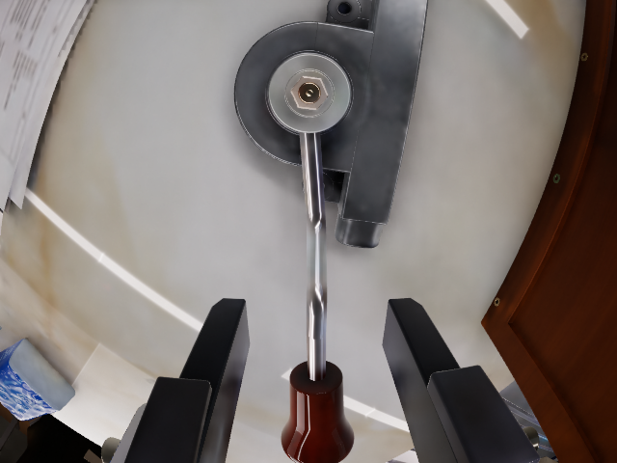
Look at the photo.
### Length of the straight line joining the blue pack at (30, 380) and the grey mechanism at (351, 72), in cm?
40.7 centimeters.

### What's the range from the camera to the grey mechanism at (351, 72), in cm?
13.5 centimeters.

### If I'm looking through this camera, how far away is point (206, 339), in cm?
6.6 centimeters.

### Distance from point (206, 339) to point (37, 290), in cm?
28.0 centimeters.

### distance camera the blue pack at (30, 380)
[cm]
22.1 centimeters.

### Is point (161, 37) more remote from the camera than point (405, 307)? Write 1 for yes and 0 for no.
1

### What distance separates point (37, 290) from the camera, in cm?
21.8 centimeters.

